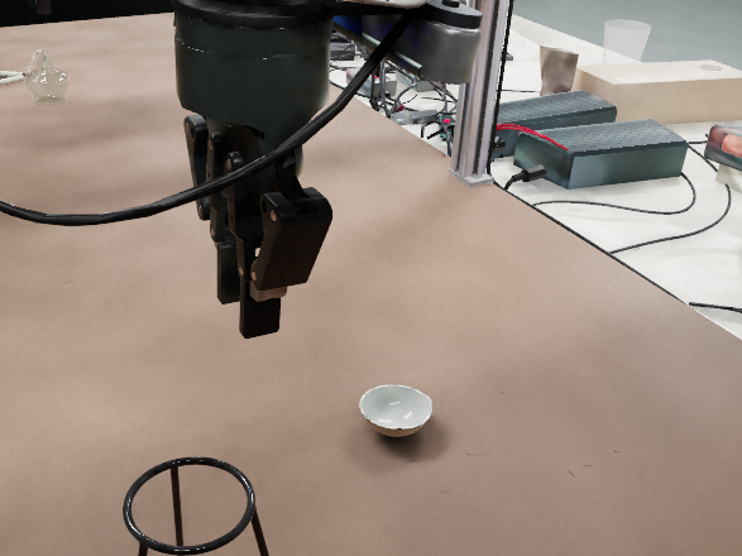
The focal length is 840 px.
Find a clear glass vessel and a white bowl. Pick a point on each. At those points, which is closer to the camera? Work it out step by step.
Clear glass vessel: pixel (51, 87), depth ≈ 149.4 cm
White bowl: pixel (398, 404), depth ≈ 80.2 cm
Comparison: 80.2 < 149.4
Answer: white bowl
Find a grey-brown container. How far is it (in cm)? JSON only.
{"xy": [556, 76], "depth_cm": 151.7}
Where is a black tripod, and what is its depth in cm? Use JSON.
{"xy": [143, 547], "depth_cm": 50.1}
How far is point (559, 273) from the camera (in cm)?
104.5
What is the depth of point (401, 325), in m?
0.937
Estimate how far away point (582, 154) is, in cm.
125.3
